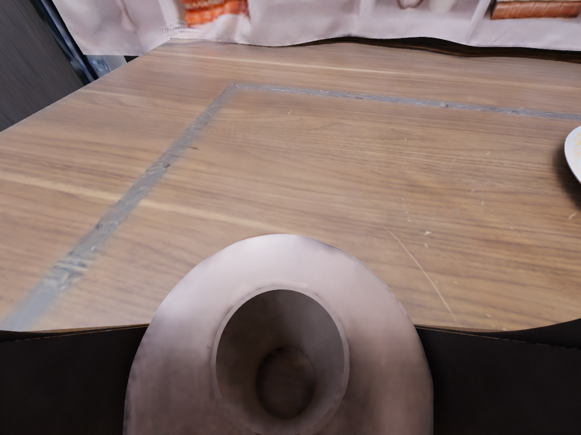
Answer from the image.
**Question:** The surface at [218, 287] and the surface at [387, 0]: which is further from the camera?
A) the surface at [218, 287]
B) the surface at [387, 0]
**Answer:** B

**Question:** The surface at [0, 201] and the surface at [571, 353]: which is further from the camera?
A) the surface at [0, 201]
B) the surface at [571, 353]
**Answer:** A

**Question:** The surface at [280, 248] and the surface at [381, 164]: which is further from the camera?
A) the surface at [280, 248]
B) the surface at [381, 164]
**Answer:** B

**Question:** How much distance lies between the surface at [218, 287] and the surface at [571, 353], point to point?
A) 6.7 centimeters
B) 12.4 centimeters
C) 2.0 centimeters
D) 3.7 centimeters
**Answer:** A

**Question:** Does the surface at [298, 279] lie beyond 10 centimeters of the camera?
A) Yes
B) No
**Answer:** B

**Question:** Work out how far the surface at [280, 248] is from the surface at [298, 279].
**Answer:** 1.2 centimeters

**Question:** Give me the direct distance from the surface at [381, 164] to the surface at [387, 0].
A) 37.7 centimeters
B) 83.0 centimeters
C) 182.6 centimeters
**Answer:** A

